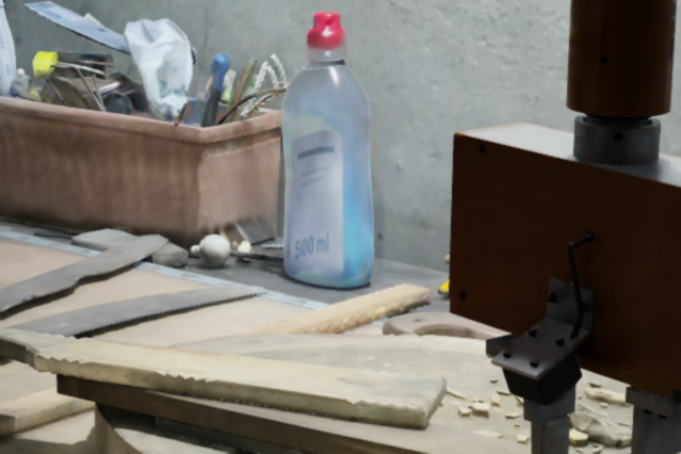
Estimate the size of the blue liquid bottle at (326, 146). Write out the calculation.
Physical size ≈ 18.6 cm
Endpoints: (325, 62), (329, 286)
Size in pixels = √((329 − 325)² + (286 − 62)²) = 224 px
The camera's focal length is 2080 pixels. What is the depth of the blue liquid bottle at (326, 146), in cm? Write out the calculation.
Distance = focal length × physical size ÷ size in pixels = 2080 × 18.6 ÷ 224 = 172.7 cm
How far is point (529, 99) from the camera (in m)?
1.71
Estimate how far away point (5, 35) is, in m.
1.91
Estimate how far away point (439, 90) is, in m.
1.76
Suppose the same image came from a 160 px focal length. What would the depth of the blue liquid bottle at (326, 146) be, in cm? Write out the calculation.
Distance = focal length × physical size ÷ size in pixels = 160 × 18.6 ÷ 224 = 13.3 cm
